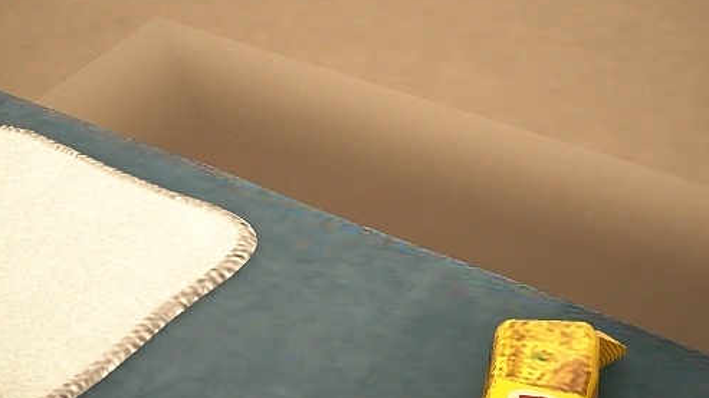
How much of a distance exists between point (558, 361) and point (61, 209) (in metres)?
0.34

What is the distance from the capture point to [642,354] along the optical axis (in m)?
1.00

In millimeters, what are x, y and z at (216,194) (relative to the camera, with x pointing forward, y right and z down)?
(1115, -87, -3)

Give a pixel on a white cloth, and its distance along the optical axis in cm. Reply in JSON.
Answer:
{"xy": [58, 283], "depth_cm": 102.1}

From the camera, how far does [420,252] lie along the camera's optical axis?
3.513ft

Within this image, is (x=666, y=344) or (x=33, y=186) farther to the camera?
(x=33, y=186)

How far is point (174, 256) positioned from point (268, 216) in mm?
76

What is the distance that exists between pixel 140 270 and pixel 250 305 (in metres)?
0.07

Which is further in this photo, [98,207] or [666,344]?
[98,207]

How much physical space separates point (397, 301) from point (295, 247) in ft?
0.26

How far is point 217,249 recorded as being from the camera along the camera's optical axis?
3.469ft

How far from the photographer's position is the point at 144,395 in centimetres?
95.0

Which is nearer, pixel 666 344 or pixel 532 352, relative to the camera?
pixel 532 352

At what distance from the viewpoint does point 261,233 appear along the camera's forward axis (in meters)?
1.08

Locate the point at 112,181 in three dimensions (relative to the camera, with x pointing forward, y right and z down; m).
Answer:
(1.113, -0.153, -0.011)

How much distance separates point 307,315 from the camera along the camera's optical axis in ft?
3.33

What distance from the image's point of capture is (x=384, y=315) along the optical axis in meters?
1.02

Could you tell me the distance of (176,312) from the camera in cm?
100.9
